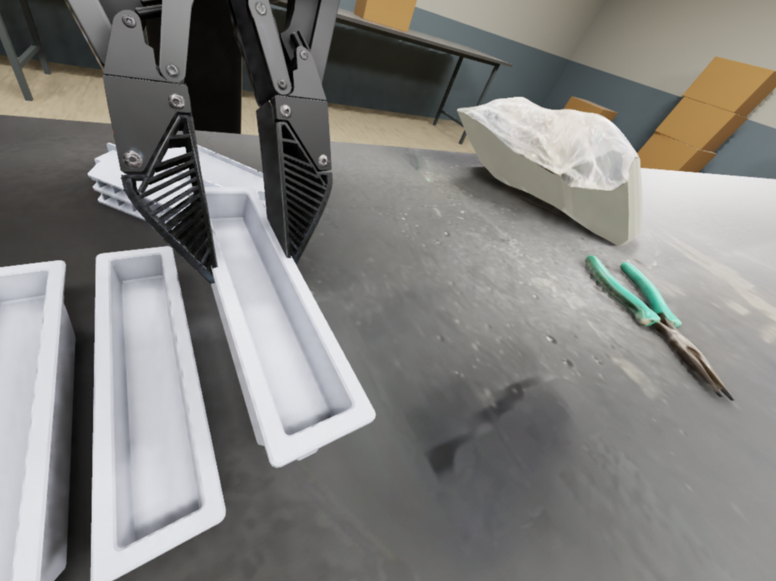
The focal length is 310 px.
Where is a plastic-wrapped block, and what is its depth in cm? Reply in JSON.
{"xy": [539, 150], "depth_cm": 41.1}
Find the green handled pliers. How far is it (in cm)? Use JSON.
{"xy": [662, 324], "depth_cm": 30.1}
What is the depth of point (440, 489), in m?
0.156
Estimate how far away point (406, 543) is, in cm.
13.7
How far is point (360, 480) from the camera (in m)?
0.150
